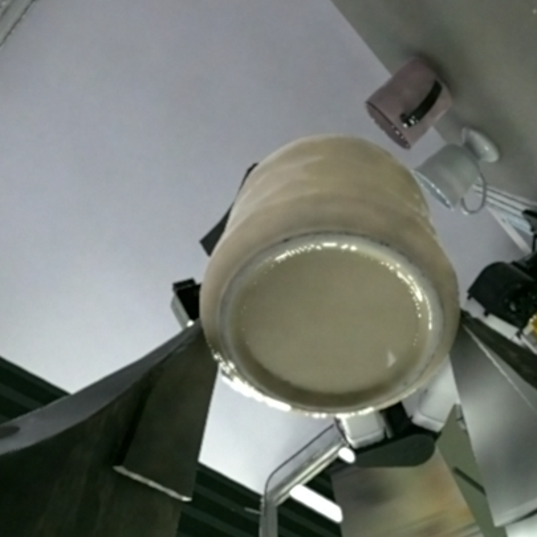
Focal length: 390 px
(1) Would a 5 centimetres slot accommodate the purple mug at pixel x=398, y=105 widthwise?
Solution: no
(2) check: width of the cream mug at pixel x=350, y=333 < 4 centimetres?
Solution: no
(3) Where along the depth axis is the light grey mug at pixel x=446, y=186, counting from the camera? Round it. Say it as you would aloud.
Solution: fifty-four centimetres
(4) Compute the depth of the purple mug at pixel x=398, y=105 in camera coordinates. Round it. Say it as you would aloud.
Solution: forty-nine centimetres
